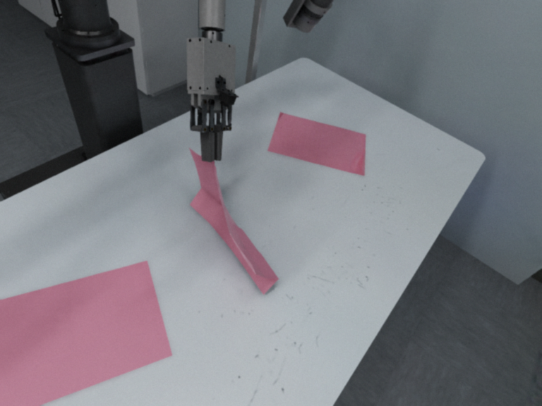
Of the spot at pixel (327, 395) and the pink paper sheet at (322, 140), the lower depth value goes to the spot at pixel (327, 395).
From where the picture was taken, the spot at pixel (188, 145) is about 1.013 m away.
In this image, the depth of the spot at pixel (470, 153) is roughly 1.219 m.
The distance from the camera to the spot at pixel (297, 154) is 1.062 m.
The camera is separated from the spot at pixel (288, 330) by 0.710 m.
